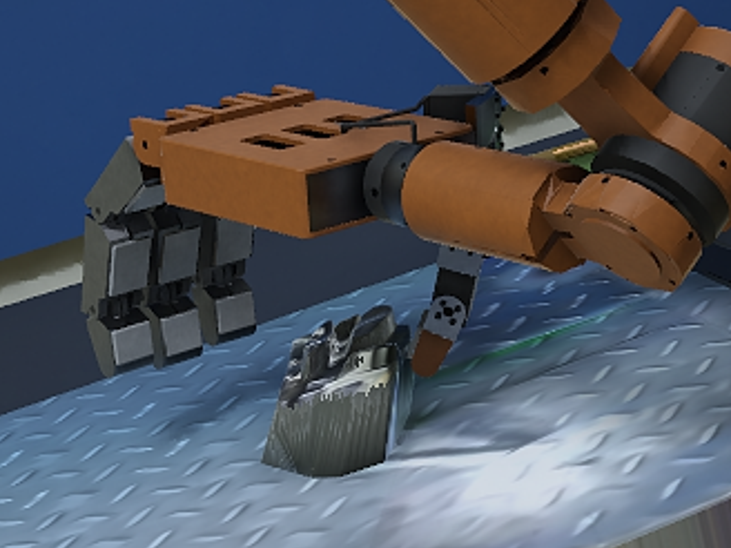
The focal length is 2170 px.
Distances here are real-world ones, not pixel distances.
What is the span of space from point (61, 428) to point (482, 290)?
290 millimetres

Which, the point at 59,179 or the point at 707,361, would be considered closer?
the point at 707,361

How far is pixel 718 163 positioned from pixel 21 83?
3.154ft

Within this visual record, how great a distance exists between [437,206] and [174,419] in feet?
1.189

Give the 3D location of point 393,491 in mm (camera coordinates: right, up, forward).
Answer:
(15, -115, 1149)

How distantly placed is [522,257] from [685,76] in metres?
0.112

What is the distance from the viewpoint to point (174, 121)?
116.0 cm

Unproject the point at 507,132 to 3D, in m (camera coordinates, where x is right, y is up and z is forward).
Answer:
(0.127, 0.127, 1.945)

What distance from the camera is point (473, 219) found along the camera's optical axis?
3.340 ft

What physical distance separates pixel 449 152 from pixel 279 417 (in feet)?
0.780

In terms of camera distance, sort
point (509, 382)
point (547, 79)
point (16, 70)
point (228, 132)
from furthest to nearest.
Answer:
point (16, 70), point (509, 382), point (228, 132), point (547, 79)

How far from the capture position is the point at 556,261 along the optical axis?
1007mm

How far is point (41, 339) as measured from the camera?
5.482 ft

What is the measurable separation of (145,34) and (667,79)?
0.906 metres

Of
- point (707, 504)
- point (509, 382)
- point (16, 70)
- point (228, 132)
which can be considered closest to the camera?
point (707, 504)

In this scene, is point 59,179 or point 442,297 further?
point 59,179

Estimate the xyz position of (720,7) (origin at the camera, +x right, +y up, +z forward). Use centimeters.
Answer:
(31.6, 23.7, 193.4)

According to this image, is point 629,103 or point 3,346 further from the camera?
point 3,346

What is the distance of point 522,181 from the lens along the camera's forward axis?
1000mm

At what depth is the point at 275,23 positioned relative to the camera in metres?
1.841

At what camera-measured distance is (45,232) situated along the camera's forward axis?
72.27 inches

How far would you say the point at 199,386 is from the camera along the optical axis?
1389mm

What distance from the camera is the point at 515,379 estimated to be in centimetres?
126.1
